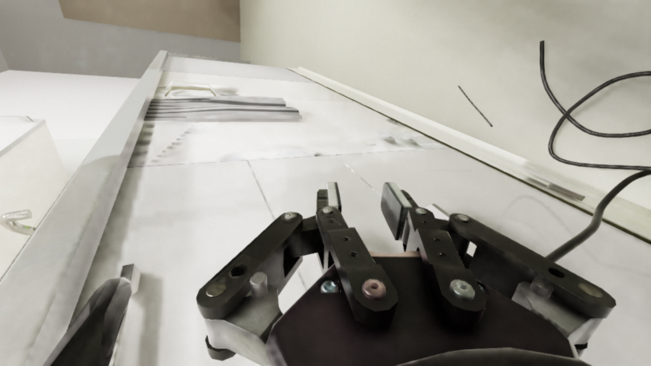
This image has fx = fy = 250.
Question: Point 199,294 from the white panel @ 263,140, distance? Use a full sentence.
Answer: Between point 199,294 and the white panel @ 263,140, the distance is 0.533 meters.

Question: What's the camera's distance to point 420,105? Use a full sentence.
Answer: Along the camera's viewing axis, point 420,105 is 0.951 meters out.

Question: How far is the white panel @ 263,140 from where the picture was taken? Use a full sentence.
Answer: Seen from the camera, the white panel @ 263,140 lies at a depth of 0.580 meters.

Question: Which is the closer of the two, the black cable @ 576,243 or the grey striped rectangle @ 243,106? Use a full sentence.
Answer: From the camera's viewpoint, the closer of the black cable @ 576,243 and the grey striped rectangle @ 243,106 is the black cable.

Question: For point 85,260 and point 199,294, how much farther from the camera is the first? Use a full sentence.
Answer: From the camera, point 85,260 is more distant than point 199,294 by 0.159 meters.

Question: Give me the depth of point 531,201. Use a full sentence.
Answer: The depth at point 531,201 is 0.499 meters.

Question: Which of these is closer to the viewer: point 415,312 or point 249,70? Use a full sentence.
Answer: Measured from the camera, the closer of point 415,312 and point 249,70 is point 415,312.

